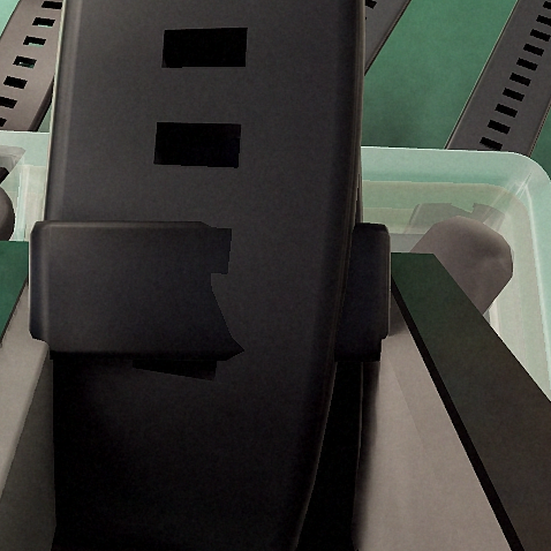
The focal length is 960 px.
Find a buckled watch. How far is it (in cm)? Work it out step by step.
Location: (199, 356)
Endpoints: (28, 311), (389, 311)
Size in pixels = 389 - 28 = 361 px
True size ≈ 2.2 cm
Distance = focal length × true size / size in pixels = 960 × 2.2 / 361 = 5.9 cm
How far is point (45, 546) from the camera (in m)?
0.060
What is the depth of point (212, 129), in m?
0.061
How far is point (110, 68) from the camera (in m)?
0.061
